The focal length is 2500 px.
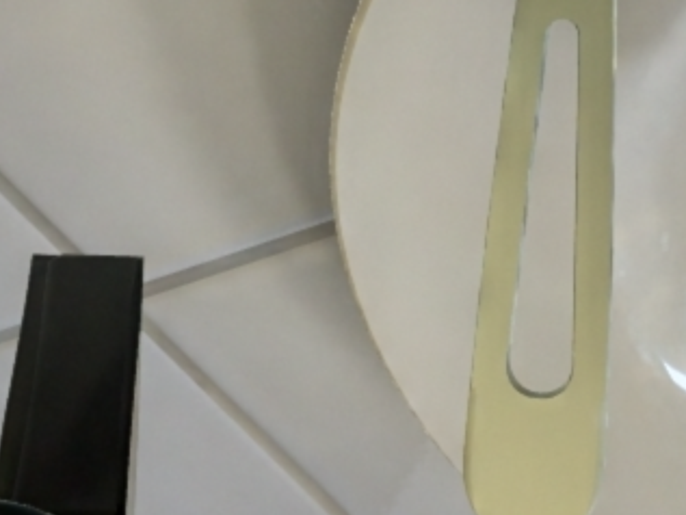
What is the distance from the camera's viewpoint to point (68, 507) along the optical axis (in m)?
0.130

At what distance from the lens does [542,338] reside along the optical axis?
0.338 metres

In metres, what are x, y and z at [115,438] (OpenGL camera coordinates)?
(-0.012, -0.010, -0.137)

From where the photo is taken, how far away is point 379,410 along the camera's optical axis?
0.391m

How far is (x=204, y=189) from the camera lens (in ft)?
1.186

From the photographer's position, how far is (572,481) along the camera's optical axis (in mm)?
227

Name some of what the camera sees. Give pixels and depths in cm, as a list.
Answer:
- spoon [529,505]: 22.8 cm

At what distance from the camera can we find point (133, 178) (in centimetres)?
36.4

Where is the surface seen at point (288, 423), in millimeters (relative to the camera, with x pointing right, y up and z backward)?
(-9, -26, -400)

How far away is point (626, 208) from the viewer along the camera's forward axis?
323 millimetres

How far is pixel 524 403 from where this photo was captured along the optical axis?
0.743 feet
